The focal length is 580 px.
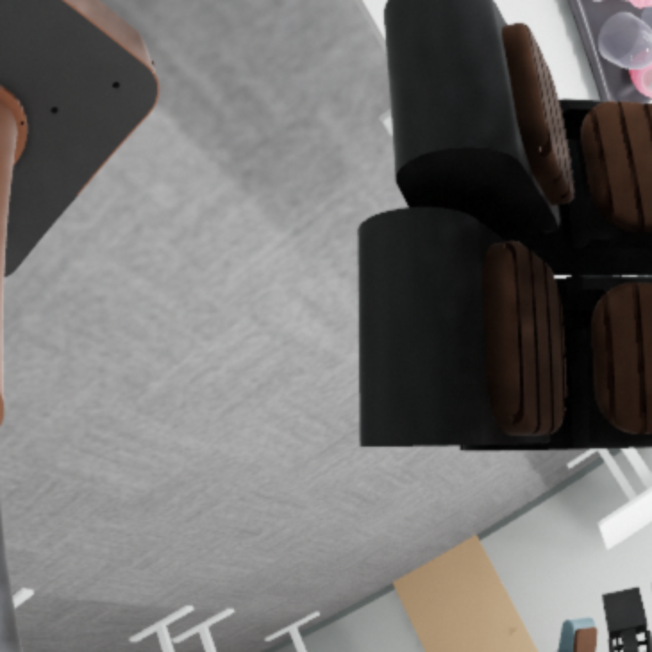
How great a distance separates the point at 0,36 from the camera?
719mm

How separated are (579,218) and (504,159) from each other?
0.083 ft

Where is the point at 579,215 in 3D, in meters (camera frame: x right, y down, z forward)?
(0.030, -0.014, 0.065)

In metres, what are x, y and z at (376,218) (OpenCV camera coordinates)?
(0.004, -0.009, 0.048)

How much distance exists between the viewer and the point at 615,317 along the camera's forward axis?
0.196 ft

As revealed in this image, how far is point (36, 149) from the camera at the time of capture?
88.1 cm

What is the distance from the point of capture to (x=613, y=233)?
63 millimetres

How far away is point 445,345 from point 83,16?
94.6 centimetres

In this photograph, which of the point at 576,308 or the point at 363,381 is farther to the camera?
the point at 576,308

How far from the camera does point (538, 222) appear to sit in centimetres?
5.9

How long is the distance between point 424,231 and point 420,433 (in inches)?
0.64

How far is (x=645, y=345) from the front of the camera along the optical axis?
0.191 ft

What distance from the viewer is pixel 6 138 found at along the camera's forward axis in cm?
73.9

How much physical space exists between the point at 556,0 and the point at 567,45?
0.188ft

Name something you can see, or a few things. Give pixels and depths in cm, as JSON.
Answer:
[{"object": "clear dome cap", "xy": [618, 47], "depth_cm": 49.3}]

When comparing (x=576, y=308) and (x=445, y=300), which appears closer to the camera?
(x=445, y=300)

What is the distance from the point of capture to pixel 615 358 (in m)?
0.059
